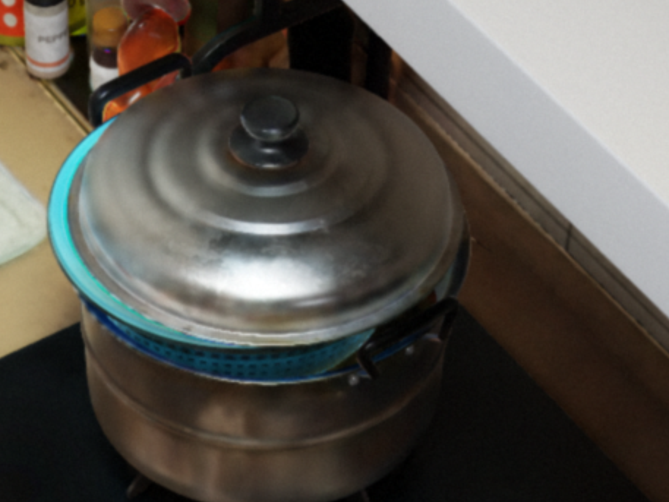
**Can you tell how far the spot at pixel (139, 498) is from the camera? No need to be exact.**
7 ft

**Can you tell how far the domed metal cover at (316, 205) is from the camera? No need to be exact.**
6 ft

**Can you tell how far the steel steamer pot at (360, 406) is from the camera? No need to be exact.**
7 ft

**Can you tell how far the spot at pixel (49, 109) is from the camera? No need to be exact.**
8 ft

**Can you tell how far the spot at pixel (242, 347) is from the camera? No need to be exact.**
6 ft

**Can you tell how far the spot at pixel (135, 19) is from the camera? No need to be exact.**
8 ft

